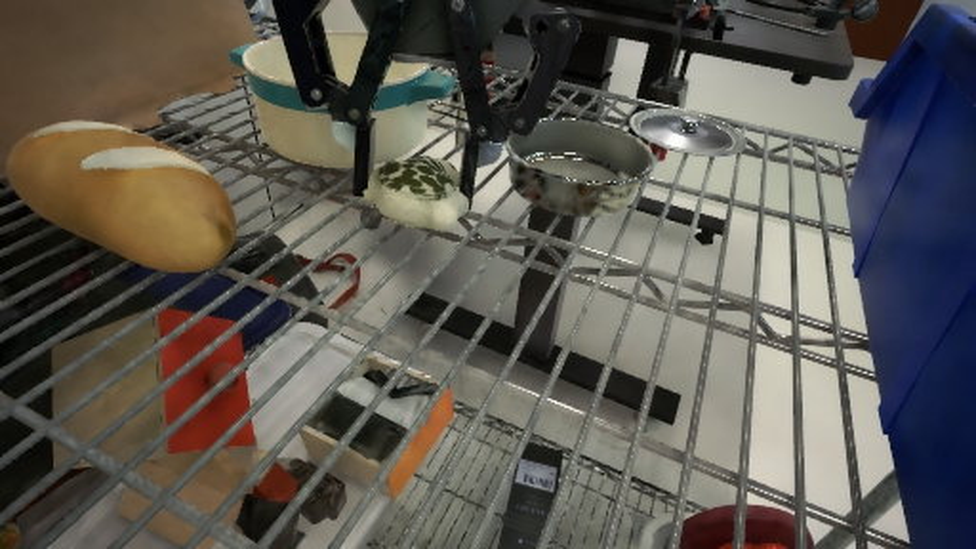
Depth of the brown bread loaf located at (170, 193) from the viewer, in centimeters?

Roughly 23.7cm.

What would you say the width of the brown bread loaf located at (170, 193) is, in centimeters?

Roughly 5.9cm.

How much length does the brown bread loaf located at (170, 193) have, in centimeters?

Roughly 12.1cm.

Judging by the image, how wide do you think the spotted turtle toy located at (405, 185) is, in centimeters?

Roughly 5.4cm.

